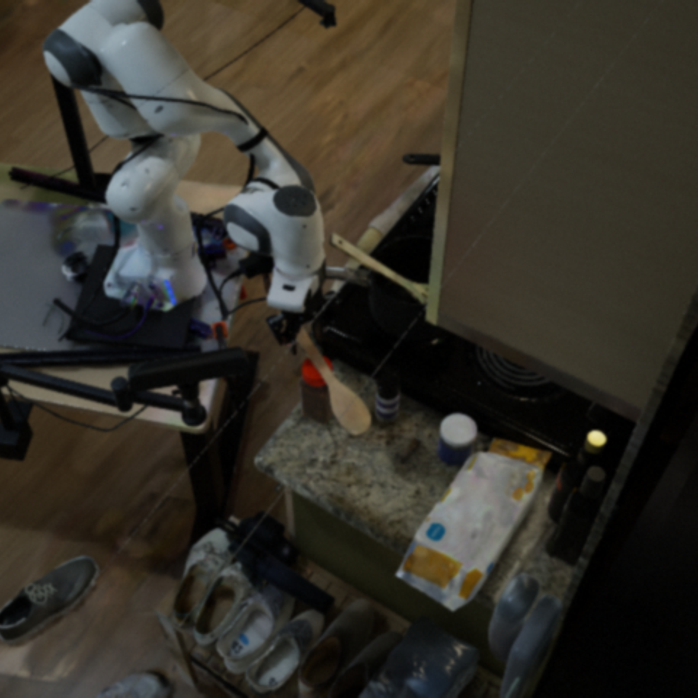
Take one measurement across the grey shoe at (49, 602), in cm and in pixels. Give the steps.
True size ≈ 11.0 cm
Opposite edges: (36, 581), (58, 616)
Size in the image = sqrt((58 - 36)^2 + (616 - 581)^2) = 41 px
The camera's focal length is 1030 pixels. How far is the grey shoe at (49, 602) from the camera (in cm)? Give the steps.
Distance = focal length * true size / size in the image = 1030 * 11.0 / 41 = 276.3 cm
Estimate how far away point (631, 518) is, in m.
2.749
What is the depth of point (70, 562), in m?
2.747
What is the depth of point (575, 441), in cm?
187.0
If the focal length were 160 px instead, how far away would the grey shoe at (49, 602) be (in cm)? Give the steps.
Distance = focal length * true size / size in the image = 160 * 11.0 / 41 = 42.9 cm
